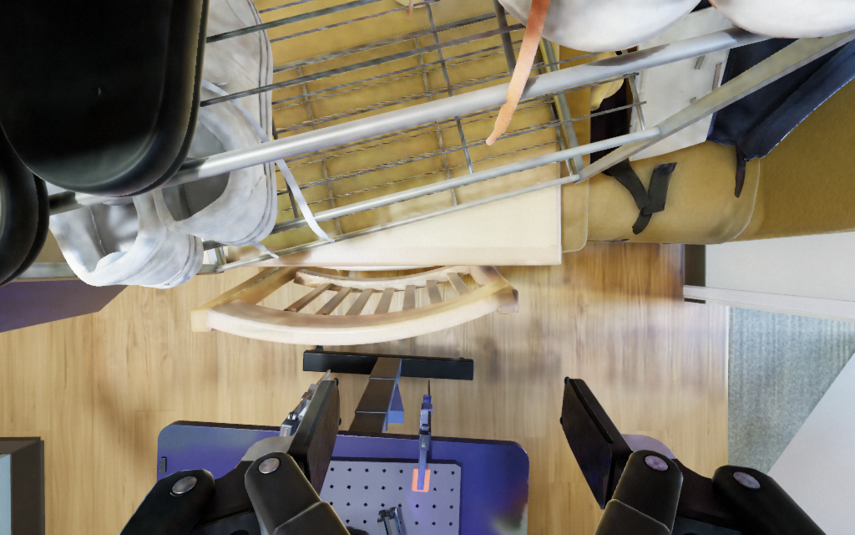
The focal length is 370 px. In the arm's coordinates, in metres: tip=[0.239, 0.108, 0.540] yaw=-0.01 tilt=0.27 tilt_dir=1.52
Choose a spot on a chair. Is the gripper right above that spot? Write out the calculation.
Chair: at (317, 327)
Where the gripper would land: (428, 291)
Error right in the image ≈ -0.156 m
Error up in the image ≈ -0.038 m
Image right, in the arm's axes = (cos(yaw), sin(yaw)) = (cos(-0.01), sin(-0.01)) = (1.000, -0.010)
Image up, in the arm's axes = (-sin(yaw), cos(yaw)) = (0.010, 1.000)
Move = error right × image right + error up × image up = -0.156 × (1.000, -0.010) + (-0.038) × (0.010, 1.000) = (-0.156, -0.036) m
Goal = tip + move = (0.239, 0.108) + (-0.156, -0.036) = (0.083, 0.072) m
Distance to move = √((-0.156)² + (-0.036)²) = 0.160 m
Lined up (within 0.02 m)? 0.160 ≥ 0.02, so no
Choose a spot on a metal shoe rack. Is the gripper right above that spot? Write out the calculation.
Metal shoe rack: at (593, 73)
Where the gripper would land: (428, 291)
Error right in the image ≈ 0.077 m
Error up in the image ≈ 0.147 m
Image right, in the arm's axes = (cos(yaw), sin(yaw)) = (cos(-0.01), sin(-0.01)) = (1.000, -0.010)
Image up, in the arm's axes = (-sin(yaw), cos(yaw)) = (0.010, 1.000)
Move = error right × image right + error up × image up = 0.077 × (1.000, -0.010) + 0.147 × (0.010, 1.000) = (0.078, 0.146) m
Goal = tip + move = (0.239, 0.108) + (0.078, 0.146) = (0.317, 0.254) m
Distance to move = √(0.078² + 0.146²) = 0.166 m
Lined up (within 0.02 m)? 0.166 ≥ 0.02, so no
